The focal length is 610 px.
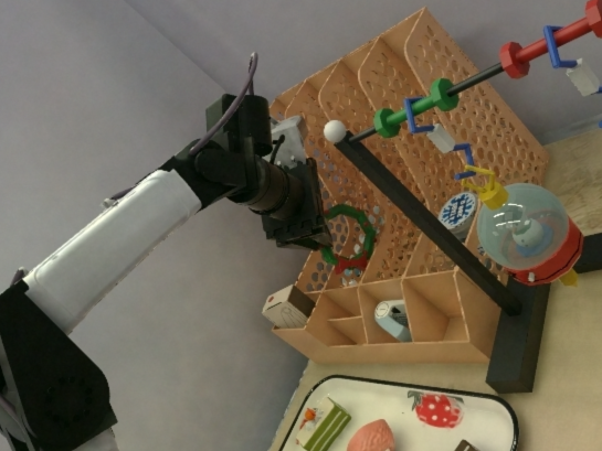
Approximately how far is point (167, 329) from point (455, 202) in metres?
0.43

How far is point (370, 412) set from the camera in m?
0.76

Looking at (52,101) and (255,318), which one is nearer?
(52,101)

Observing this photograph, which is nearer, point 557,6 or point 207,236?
point 557,6

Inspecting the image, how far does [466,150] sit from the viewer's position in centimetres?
51.9

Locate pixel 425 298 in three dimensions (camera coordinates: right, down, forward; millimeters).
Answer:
(152, 89, 740)

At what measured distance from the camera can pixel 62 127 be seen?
82.3cm

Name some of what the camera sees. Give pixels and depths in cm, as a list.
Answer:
- hanging rack [521,352]: 61.1 cm
- clear globe ornament [506,217]: 51.6 cm
- wreath [359,262]: 82.6 cm
- pink round sweet [365,444]: 65.9 cm

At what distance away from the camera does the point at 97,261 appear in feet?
1.71

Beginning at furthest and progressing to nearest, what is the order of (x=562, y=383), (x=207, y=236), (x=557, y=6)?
(x=207, y=236)
(x=557, y=6)
(x=562, y=383)

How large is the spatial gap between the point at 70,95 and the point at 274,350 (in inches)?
18.55

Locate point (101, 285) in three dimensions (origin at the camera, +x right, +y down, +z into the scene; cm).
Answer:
(-16.8, 5.0, 51.9)

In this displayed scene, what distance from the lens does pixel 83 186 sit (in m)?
0.82

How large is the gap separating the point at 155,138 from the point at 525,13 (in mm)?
534

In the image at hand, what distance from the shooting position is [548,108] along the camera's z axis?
0.84 metres

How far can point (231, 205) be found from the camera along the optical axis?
946 millimetres

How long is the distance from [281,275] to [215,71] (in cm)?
35.1

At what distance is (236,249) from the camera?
0.93 metres
